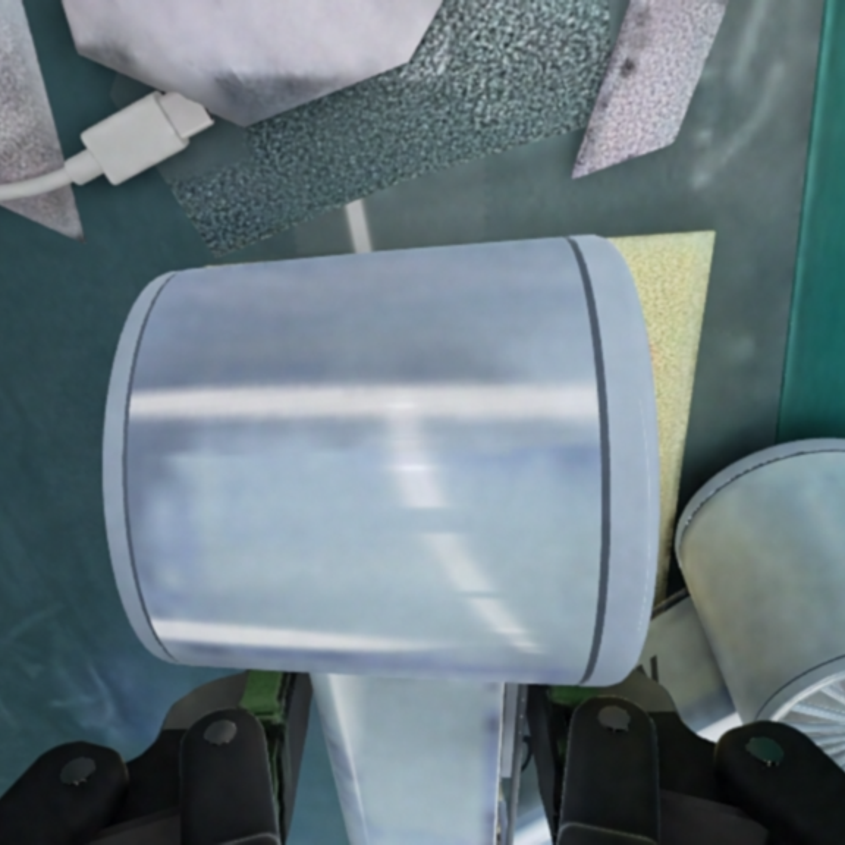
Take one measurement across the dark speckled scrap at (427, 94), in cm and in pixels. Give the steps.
Real size: about 8.9 cm
Endpoints: (168, 187), (609, 29)
Size in the image = sqrt((609 - 168)^2 + (187 - 29)^2) = 468 px
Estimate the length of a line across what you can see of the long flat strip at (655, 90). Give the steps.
Real size: about 1.7 cm
Endpoints: (604, 73), (689, 102)
Size in the image = sqrt((689 - 604)^2 + (102 - 73)^2) = 90 px
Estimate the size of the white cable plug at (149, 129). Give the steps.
Real size: about 2.9 cm
Endpoints: (68, 176), (197, 103)
Size in the image = sqrt((197 - 68)^2 + (176 - 103)^2) = 148 px
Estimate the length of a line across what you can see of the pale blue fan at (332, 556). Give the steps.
Real size: about 5.8 cm
Endpoints: (114, 573), (658, 531)
Size in the image = sqrt((658 - 114)^2 + (573 - 531)^2) = 546 px
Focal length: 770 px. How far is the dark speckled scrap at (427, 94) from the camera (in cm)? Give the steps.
Depth = focal length * real size / size in the image = 770 * 8.9 / 468 = 14.6 cm
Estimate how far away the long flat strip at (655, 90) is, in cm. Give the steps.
Depth = focal length * real size / size in the image = 770 * 1.7 / 90 = 14.5 cm
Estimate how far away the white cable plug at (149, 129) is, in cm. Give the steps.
Depth = focal length * real size / size in the image = 770 * 2.9 / 148 = 15.1 cm
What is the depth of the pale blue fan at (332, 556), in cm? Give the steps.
Depth = focal length * real size / size in the image = 770 * 5.8 / 546 = 8.2 cm
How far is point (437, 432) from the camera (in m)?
0.079
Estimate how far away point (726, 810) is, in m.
0.101
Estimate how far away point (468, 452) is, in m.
0.078
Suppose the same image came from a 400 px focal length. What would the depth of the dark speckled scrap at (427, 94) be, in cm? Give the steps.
Depth = focal length * real size / size in the image = 400 * 8.9 / 468 = 7.6 cm
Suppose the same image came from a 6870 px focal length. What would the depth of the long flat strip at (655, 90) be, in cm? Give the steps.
Depth = focal length * real size / size in the image = 6870 * 1.7 / 90 = 129.8 cm
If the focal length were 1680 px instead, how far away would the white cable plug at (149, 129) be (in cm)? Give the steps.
Depth = focal length * real size / size in the image = 1680 * 2.9 / 148 = 32.9 cm
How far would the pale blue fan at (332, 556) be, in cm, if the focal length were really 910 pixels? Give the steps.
Depth = focal length * real size / size in the image = 910 * 5.8 / 546 = 9.7 cm
